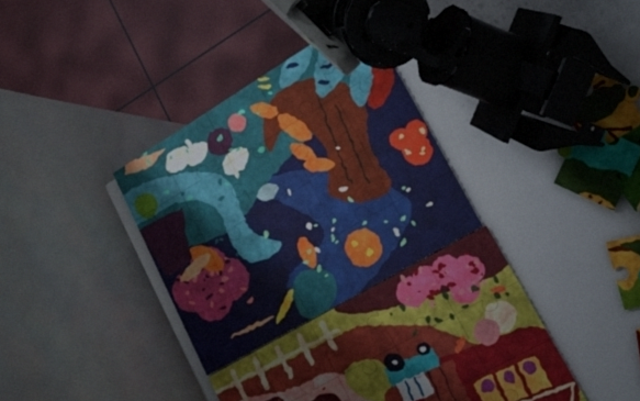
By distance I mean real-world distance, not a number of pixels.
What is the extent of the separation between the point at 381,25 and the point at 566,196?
0.253m

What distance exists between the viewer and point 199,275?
0.858m

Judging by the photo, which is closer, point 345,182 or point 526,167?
point 526,167

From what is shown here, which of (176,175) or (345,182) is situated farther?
(176,175)

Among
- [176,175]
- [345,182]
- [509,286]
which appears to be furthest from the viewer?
[176,175]

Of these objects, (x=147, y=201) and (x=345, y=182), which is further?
(x=147, y=201)

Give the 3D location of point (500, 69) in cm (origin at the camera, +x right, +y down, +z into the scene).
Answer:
(13.5, -9.8, 64.8)

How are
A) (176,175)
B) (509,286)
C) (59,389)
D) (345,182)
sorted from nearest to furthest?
(59,389) → (509,286) → (345,182) → (176,175)

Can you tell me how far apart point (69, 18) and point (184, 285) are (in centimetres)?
110.0

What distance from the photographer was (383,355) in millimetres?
797

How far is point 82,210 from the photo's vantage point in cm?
86.5

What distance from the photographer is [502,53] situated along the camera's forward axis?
0.647m

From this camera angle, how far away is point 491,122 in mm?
686

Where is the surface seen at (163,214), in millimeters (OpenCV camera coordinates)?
(-157, 14, 872)

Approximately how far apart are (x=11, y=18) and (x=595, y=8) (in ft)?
4.657

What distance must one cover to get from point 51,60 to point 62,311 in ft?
3.827

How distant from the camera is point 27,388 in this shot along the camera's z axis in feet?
2.178

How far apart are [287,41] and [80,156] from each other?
787 millimetres

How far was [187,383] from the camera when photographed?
2.852 ft

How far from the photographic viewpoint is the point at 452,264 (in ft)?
2.555

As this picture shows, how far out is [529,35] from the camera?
669mm

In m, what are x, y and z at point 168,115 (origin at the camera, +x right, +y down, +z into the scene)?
(-0.298, -0.166, 1.712)

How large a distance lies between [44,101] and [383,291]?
40.8 centimetres
